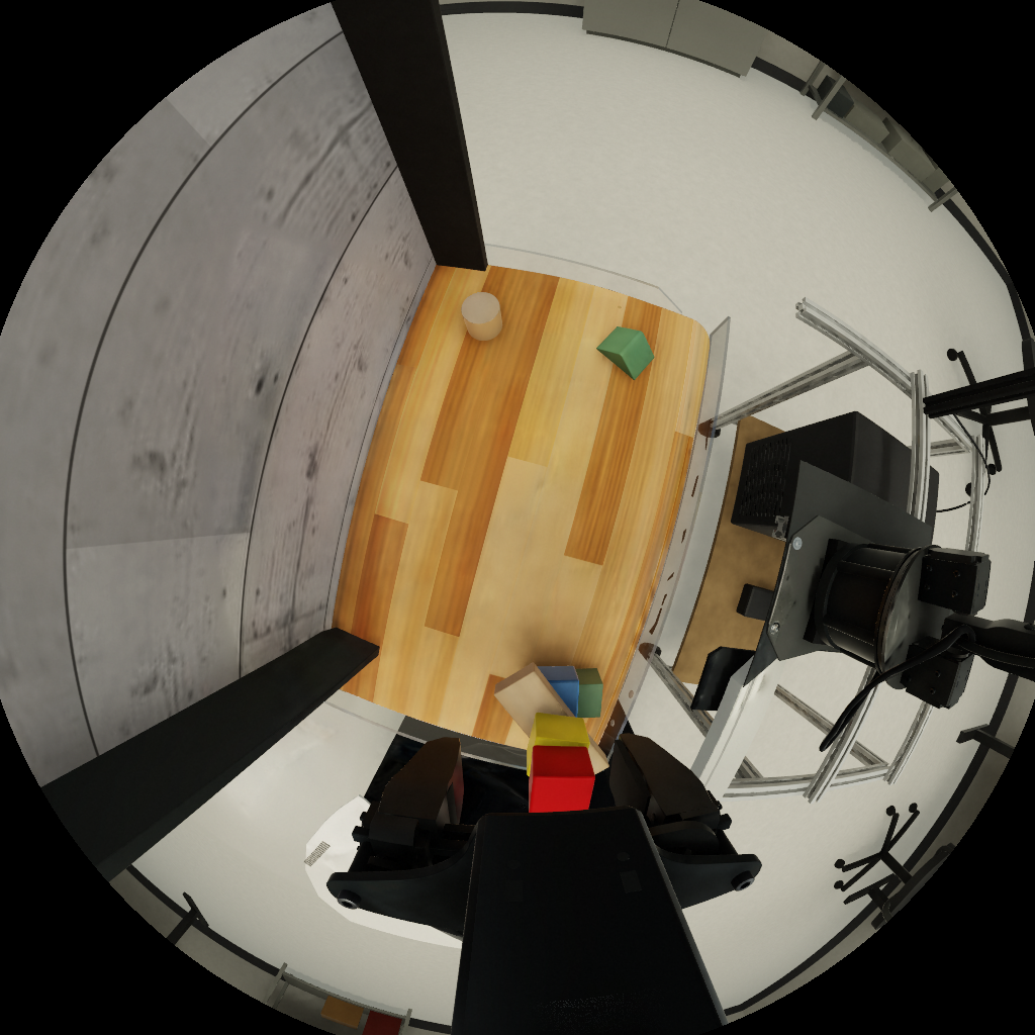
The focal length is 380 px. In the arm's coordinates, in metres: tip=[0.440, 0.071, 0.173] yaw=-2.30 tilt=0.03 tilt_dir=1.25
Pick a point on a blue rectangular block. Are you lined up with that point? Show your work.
Blue rectangular block: pixel (560, 675)
Where the gripper would land: (533, 626)
Error right in the picture ~ 0.017 m
Error up in the picture ~ -0.019 m
Picture right, in the arm's axes = (cos(yaw), sin(yaw)) = (cos(-2.30), sin(-2.30)) = (-0.666, -0.746)
Picture up, in the arm's axes = (-sin(yaw), cos(yaw)) = (0.746, -0.666)
Move = error right * picture right + error up * picture up = 0.017 * (-0.666, -0.746) + (-0.019) * (0.746, -0.666) = (-0.025, 0.000) m
Goal = tip + move = (0.440, 0.071) + (-0.025, 0.000) = (0.415, 0.071) m
Length of the move = sqrt((-0.025)**2 + 0.000**2) = 0.025 m
Lined up (within 0.02 m)? 0.025 >= 0.02, so no
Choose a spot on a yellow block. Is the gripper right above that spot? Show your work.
Yellow block: pixel (557, 734)
Where the gripper would land: (533, 626)
Error right in the picture ~ 0.012 m
Error up in the picture ~ -0.034 m
Picture right, in the arm's axes = (cos(yaw), sin(yaw)) = (cos(-2.30), sin(-2.30)) = (-0.666, -0.746)
Picture up, in the arm's axes = (-sin(yaw), cos(yaw)) = (0.746, -0.666)
Move = error right * picture right + error up * picture up = 0.012 * (-0.666, -0.746) + (-0.034) * (0.746, -0.666) = (-0.033, 0.014) m
Goal = tip + move = (0.440, 0.071) + (-0.033, 0.014) = (0.407, 0.085) m
Length of the move = sqrt((-0.033)**2 + 0.014**2) = 0.036 m
Lined up (within 0.02 m)? 0.036 >= 0.02, so no
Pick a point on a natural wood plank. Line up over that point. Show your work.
Natural wood plank: pixel (519, 696)
Where the gripper would land: (533, 626)
Error right in the picture ~ -0.010 m
Error up in the picture ~ -0.022 m
Picture right, in the arm's axes = (cos(yaw), sin(yaw)) = (cos(-2.30), sin(-2.30)) = (-0.666, -0.746)
Picture up, in the arm's axes = (-sin(yaw), cos(yaw)) = (0.746, -0.666)
Move = error right * picture right + error up * picture up = -0.010 * (-0.666, -0.746) + (-0.022) * (0.746, -0.666) = (-0.010, 0.022) m
Goal = tip + move = (0.440, 0.071) + (-0.010, 0.022) = (0.430, 0.093) m
Length of the move = sqrt((-0.010)**2 + 0.022**2) = 0.024 m
Lined up already (within 0.02 m)? 0.024 >= 0.02, so no
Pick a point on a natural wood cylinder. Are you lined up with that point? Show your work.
Natural wood cylinder: pixel (484, 314)
Where the gripper would land: (533, 626)
Error right in the picture ~ -0.037 m
Error up in the picture ~ 0.229 m
Picture right, in the arm's axes = (cos(yaw), sin(yaw)) = (cos(-2.30), sin(-2.30)) = (-0.666, -0.746)
Picture up, in the arm's axes = (-sin(yaw), cos(yaw)) = (0.746, -0.666)
Move = error right * picture right + error up * picture up = -0.037 * (-0.666, -0.746) + 0.229 * (0.746, -0.666) = (0.195, -0.125) m
Goal = tip + move = (0.440, 0.071) + (0.195, -0.125) = (0.635, -0.054) m
Length of the move = sqrt(0.195**2 + (-0.125)**2) = 0.232 m
Lined up (within 0.02 m)? 0.232 >= 0.02, so no
